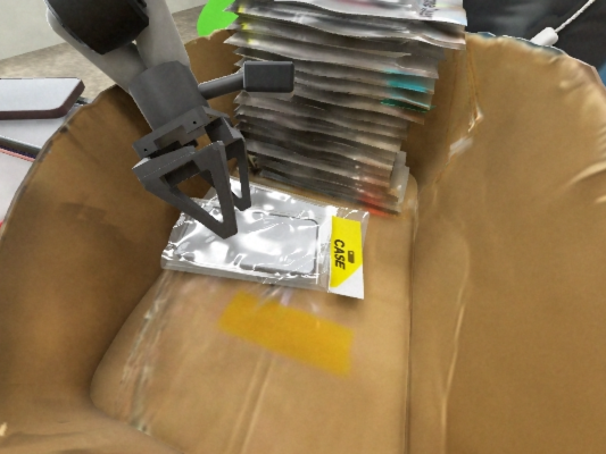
<question>Find the distance between the white power cord at (548,36) and the clear package at (267,241).</question>
<answer>The distance is about 39.7 cm.</answer>
<question>Find the distance between point (84,425) and point (481,422).</question>
<answer>The distance is about 26.4 cm.</answer>
<question>Find the distance between point (298,386) and point (277,291).</question>
<answer>The distance is about 9.7 cm.</answer>
<question>Find the distance between point (184,204) and point (101,294).</question>
<answer>The distance is about 11.9 cm.</answer>
<question>Of the clear package at (267,241) and point (84,425), which sits deeper in the scene?</question>
<answer>The clear package at (267,241) sits farther back.</answer>
